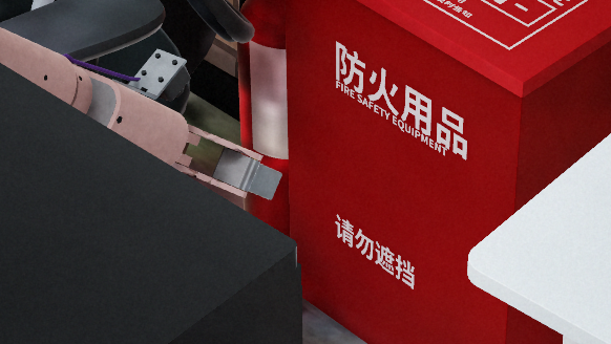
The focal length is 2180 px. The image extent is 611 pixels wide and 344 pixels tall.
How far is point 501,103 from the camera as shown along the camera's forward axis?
2.23m

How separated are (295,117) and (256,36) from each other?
0.349 feet

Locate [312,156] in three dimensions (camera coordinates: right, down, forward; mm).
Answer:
(8, -18, 2546)

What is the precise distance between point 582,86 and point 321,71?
320mm

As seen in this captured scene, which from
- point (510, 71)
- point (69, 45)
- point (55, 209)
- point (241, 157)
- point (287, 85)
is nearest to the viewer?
point (55, 209)

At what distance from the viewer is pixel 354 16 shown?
7.721ft

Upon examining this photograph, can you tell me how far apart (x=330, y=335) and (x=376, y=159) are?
1.002ft

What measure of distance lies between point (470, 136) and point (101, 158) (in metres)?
1.66

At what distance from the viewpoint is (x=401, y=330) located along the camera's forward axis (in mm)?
2580

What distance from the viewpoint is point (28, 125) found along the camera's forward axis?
0.67 meters

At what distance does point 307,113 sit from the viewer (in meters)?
2.51

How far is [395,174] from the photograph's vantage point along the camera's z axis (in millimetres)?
2437

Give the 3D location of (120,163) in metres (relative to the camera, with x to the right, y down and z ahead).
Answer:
(-0.056, -0.003, 0.655)

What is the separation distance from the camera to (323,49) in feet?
7.96

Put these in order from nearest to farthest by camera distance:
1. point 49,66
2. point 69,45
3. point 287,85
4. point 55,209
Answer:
point 55,209
point 49,66
point 69,45
point 287,85

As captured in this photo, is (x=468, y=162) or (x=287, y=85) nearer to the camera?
(x=468, y=162)

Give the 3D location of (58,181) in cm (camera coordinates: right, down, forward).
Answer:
(-7.3, 0.3, 64.9)

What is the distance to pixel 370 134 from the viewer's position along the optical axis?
243.7 centimetres

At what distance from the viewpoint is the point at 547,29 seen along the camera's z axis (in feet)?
7.40

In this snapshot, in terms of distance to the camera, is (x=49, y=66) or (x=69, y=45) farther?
(x=69, y=45)

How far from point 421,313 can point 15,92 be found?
187.2cm

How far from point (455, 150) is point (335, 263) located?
13.42 inches
